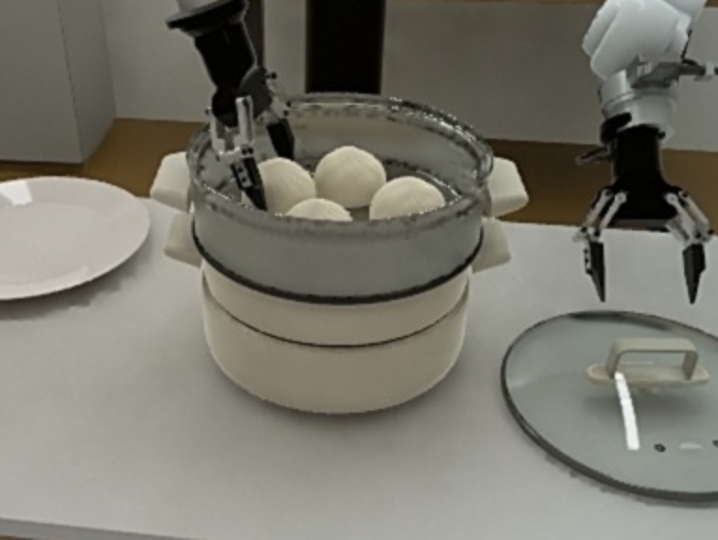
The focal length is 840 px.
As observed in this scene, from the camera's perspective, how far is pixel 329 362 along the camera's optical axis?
2.572 feet

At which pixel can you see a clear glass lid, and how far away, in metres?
(634,437), 0.790 metres

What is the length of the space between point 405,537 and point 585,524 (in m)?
0.157

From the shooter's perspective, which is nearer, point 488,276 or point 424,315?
point 424,315

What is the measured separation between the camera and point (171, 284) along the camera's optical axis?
102.0cm

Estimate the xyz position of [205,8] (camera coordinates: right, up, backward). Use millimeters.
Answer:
(-140, 235, -768)

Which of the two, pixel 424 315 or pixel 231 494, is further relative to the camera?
pixel 424 315

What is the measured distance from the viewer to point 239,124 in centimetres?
80.3

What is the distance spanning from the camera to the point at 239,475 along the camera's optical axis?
75.7cm

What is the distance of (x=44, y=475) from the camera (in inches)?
29.30

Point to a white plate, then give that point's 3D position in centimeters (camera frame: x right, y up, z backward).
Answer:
(27, 242), at (-43.3, 3.5, -107.5)

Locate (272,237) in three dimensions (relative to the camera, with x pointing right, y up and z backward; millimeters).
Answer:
(-75, 28, -722)

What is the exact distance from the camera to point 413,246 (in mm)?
735

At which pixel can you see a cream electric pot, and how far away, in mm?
[302, 342], 783 mm

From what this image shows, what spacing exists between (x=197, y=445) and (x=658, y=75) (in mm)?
592

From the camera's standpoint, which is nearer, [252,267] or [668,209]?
[252,267]

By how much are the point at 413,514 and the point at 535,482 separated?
0.396 feet

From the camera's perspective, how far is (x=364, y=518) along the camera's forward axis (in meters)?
0.722

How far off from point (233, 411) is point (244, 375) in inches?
1.48

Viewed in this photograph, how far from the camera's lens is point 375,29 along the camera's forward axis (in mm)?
1343
